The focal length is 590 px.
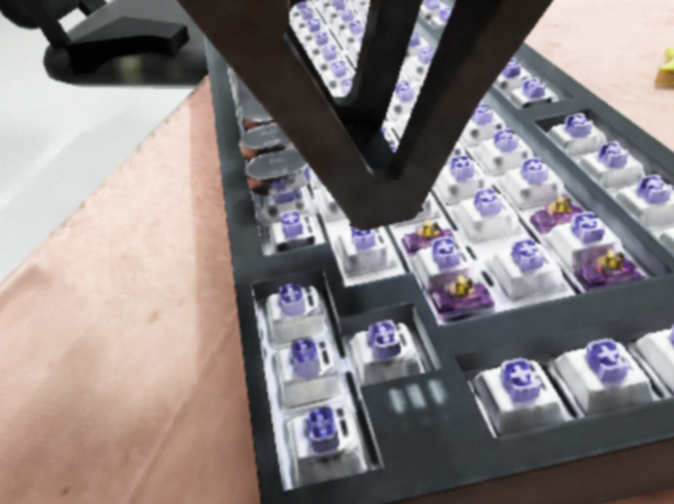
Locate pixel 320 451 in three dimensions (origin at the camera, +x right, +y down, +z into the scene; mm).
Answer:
(-4, 40, 126)

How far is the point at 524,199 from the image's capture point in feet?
0.61

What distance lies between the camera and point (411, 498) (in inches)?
4.66

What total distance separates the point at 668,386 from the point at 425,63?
0.16m

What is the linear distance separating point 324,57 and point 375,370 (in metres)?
0.18

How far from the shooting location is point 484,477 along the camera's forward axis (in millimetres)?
120

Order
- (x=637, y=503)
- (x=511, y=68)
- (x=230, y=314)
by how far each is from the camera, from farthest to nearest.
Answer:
(x=511, y=68)
(x=230, y=314)
(x=637, y=503)

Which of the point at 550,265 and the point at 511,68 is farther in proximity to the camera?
the point at 511,68

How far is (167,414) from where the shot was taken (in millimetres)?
159

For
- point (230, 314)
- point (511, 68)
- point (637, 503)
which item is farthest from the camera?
point (511, 68)

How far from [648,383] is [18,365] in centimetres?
16.4

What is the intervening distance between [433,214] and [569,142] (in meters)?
0.05

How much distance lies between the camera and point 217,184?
9.38 inches

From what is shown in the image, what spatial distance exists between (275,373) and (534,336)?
0.200 feet

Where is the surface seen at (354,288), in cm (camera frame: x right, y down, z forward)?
(0.4, 0.9, 15.9)

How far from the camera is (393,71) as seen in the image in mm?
151

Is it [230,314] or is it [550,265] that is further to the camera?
[230,314]

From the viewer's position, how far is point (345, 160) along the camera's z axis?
11.9cm

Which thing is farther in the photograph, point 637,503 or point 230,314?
point 230,314

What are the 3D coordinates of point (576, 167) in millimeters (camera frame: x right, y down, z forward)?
(72, -27, 188)

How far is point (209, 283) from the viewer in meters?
0.20

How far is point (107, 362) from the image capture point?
0.17m
